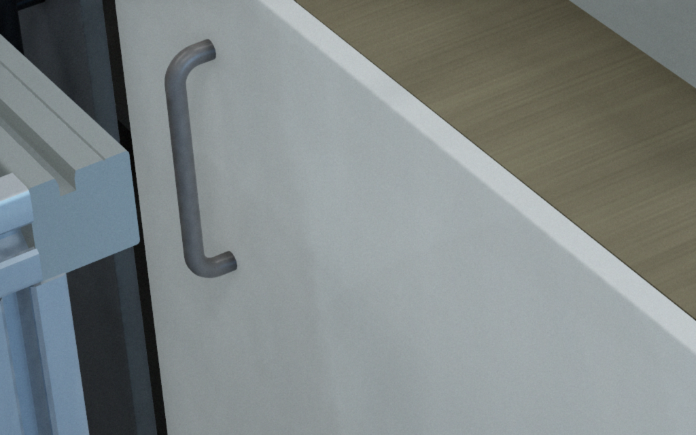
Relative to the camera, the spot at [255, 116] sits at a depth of 122.2 centimetres.
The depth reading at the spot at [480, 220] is 106.7 centimetres.
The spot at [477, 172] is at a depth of 105.9 centimetres.
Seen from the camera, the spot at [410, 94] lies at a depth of 110.7 centimetres.
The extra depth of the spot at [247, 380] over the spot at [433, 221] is 23.9 centimetres.
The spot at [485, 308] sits 109.1 centimetres from the camera.
